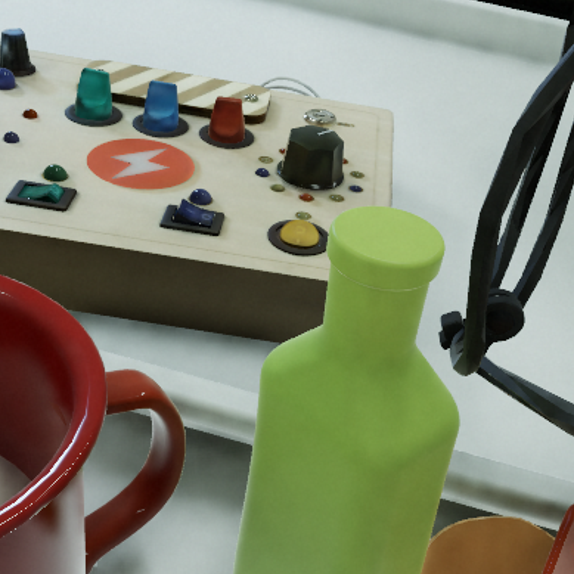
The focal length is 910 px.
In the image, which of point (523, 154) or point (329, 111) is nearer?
point (523, 154)

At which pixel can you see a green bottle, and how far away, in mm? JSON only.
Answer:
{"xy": [381, 427], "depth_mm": 171}

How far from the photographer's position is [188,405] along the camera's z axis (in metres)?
0.257

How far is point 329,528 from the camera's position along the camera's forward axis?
187mm

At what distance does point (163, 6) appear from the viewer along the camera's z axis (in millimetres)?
607

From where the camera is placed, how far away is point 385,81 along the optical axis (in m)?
0.550

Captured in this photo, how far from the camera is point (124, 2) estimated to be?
1.981 feet

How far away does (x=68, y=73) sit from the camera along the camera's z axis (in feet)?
1.379

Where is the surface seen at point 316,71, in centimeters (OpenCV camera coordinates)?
(1.8, -12.5, 54.9)

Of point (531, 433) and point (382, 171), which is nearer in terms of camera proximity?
point (531, 433)

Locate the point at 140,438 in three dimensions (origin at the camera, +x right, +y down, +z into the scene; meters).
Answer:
(-0.046, 0.048, 0.286)

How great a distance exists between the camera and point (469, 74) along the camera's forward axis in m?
0.579

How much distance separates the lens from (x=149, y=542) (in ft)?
0.826

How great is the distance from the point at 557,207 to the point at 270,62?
330 millimetres

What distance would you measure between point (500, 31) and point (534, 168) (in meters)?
0.385

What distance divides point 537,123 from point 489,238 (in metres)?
0.024

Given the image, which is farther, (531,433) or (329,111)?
(329,111)

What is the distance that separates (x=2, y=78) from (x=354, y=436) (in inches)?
11.19
